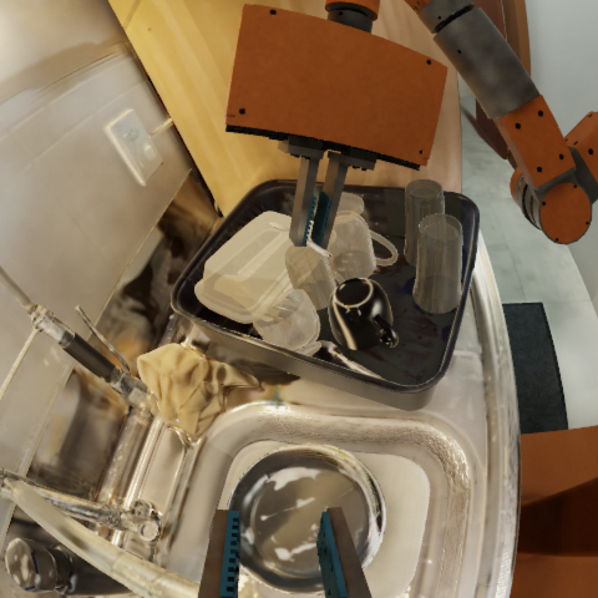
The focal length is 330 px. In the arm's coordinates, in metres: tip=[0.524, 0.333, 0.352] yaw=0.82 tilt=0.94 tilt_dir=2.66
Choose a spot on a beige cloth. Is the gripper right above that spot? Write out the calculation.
Beige cloth: at (209, 381)
Where the gripper would land: (353, 531)
Offset right in the picture ≈ -0.178 m
Offset up in the picture ≈ 0.221 m
Picture right, in the arm's axes = (cos(yaw), sin(yaw)) = (cos(0.82), sin(0.82)) = (0.682, 0.731)
Picture up, in the arm's axes = (-sin(yaw), cos(yaw)) = (-0.731, 0.682)
Move = offset right × picture right + offset up × picture up = -0.178 × (0.682, 0.731) + 0.221 × (-0.731, 0.682) = (-0.283, 0.021) m
Target = tip + move = (0.524, 0.333) + (-0.283, 0.021) = (0.241, 0.354) m
Length of the move = √((-0.283)² + 0.021²) = 0.284 m
Lined up (within 0.02 m)? 0.284 ≥ 0.02, so no
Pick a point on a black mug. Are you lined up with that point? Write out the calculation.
Black mug: at (363, 303)
Where the gripper would land: (353, 531)
Offset right in the picture ≈ 0.058 m
Offset up in the picture ≈ 0.239 m
Picture right, in the arm's axes = (cos(yaw), sin(yaw)) = (cos(0.82), sin(0.82)) = (0.682, 0.731)
Picture up, in the arm's axes = (-sin(yaw), cos(yaw)) = (-0.731, 0.682)
Move = offset right × picture right + offset up × picture up = 0.058 × (0.682, 0.731) + 0.239 × (-0.731, 0.682) = (-0.135, 0.205) m
Target = tip + move = (0.524, 0.333) + (-0.135, 0.205) = (0.389, 0.538) m
Length of the move = √((-0.135)² + 0.205²) = 0.245 m
Lined up (within 0.02 m)? 0.245 ≥ 0.02, so no
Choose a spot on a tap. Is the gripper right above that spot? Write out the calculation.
Tap: at (76, 536)
Where the gripper would land: (353, 531)
Offset right in the picture ≈ -0.152 m
Offset up in the picture ≈ -0.019 m
Picture right, in the arm's axes = (cos(yaw), sin(yaw)) = (cos(0.82), sin(0.82)) = (0.682, 0.731)
Picture up, in the arm's axes = (-sin(yaw), cos(yaw)) = (-0.731, 0.682)
Move = offset right × picture right + offset up × picture up = -0.152 × (0.682, 0.731) + (-0.019) × (-0.731, 0.682) = (-0.090, -0.124) m
Target = tip + move = (0.524, 0.333) + (-0.090, -0.124) = (0.434, 0.209) m
Length of the move = √((-0.090)² + (-0.124)²) = 0.153 m
Lined up (within 0.02 m)? 0.153 ≥ 0.02, so no
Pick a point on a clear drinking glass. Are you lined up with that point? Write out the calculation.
Clear drinking glass: at (444, 267)
Where the gripper would land: (353, 531)
Offset right in the picture ≈ 0.162 m
Offset up in the picture ≈ 0.248 m
Picture right, in the arm's axes = (cos(yaw), sin(yaw)) = (cos(0.82), sin(0.82)) = (0.682, 0.731)
Picture up, in the arm's axes = (-sin(yaw), cos(yaw)) = (-0.731, 0.682)
Move = offset right × picture right + offset up × picture up = 0.162 × (0.682, 0.731) + 0.248 × (-0.731, 0.682) = (-0.071, 0.288) m
Target = tip + move = (0.524, 0.333) + (-0.071, 0.288) = (0.453, 0.621) m
Length of the move = √((-0.071)² + 0.288²) = 0.297 m
Lined up (within 0.02 m)? 0.297 ≥ 0.02, so no
